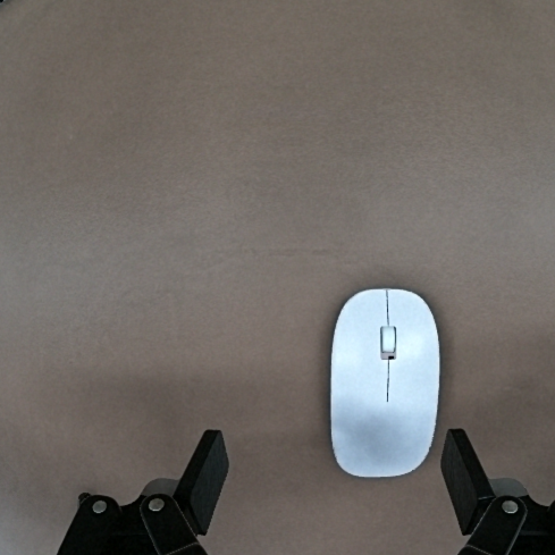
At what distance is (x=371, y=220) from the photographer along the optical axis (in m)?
0.19

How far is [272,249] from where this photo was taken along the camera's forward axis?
7.94 inches

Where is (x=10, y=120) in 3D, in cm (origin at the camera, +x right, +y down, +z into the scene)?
(-27.3, -15.6, 25.0)

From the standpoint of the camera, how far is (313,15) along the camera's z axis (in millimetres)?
199

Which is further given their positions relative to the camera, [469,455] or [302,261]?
[302,261]

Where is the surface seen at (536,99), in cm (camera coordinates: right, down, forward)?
(17.5, -13.3, 17.1)

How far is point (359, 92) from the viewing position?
0.19 meters

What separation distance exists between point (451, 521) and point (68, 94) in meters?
0.46

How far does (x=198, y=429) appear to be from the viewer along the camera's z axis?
21.1 centimetres

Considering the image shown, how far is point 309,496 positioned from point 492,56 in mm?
337

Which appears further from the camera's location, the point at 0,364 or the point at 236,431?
the point at 0,364

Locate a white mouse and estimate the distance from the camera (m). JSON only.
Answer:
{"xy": [371, 326], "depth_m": 0.173}

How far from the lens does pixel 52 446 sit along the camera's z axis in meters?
0.24

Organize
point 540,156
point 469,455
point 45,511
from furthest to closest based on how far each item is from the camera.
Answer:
point 45,511 → point 540,156 → point 469,455

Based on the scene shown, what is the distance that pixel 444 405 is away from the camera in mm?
183

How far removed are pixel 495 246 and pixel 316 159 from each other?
0.400 feet

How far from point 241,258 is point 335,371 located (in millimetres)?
86

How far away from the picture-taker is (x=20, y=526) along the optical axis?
0.850ft
